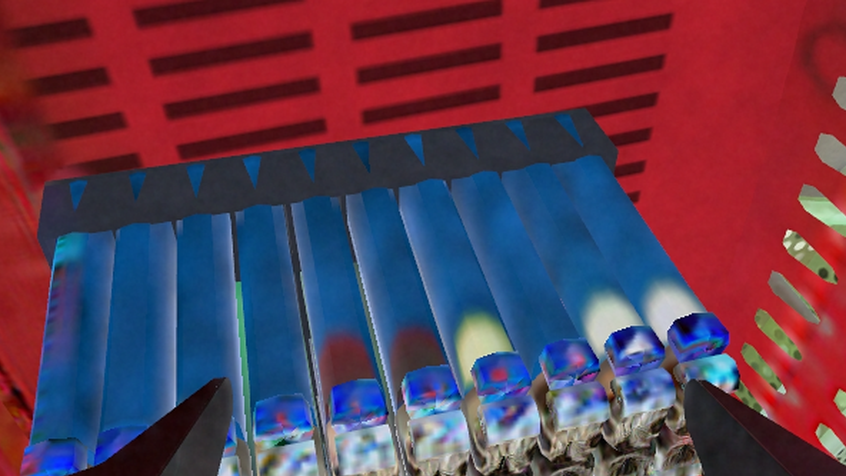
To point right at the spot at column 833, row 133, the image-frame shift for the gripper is up.
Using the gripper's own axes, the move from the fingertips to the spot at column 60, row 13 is 7.4 cm to the left, 4.8 cm up and 5.6 cm forward.
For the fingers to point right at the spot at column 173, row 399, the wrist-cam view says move down.
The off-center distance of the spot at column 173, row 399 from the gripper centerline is 5.2 cm to the left.
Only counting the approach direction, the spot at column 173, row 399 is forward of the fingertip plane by 2.4 cm.
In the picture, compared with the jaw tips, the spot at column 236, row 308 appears higher.
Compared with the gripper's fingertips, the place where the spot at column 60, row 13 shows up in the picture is higher.
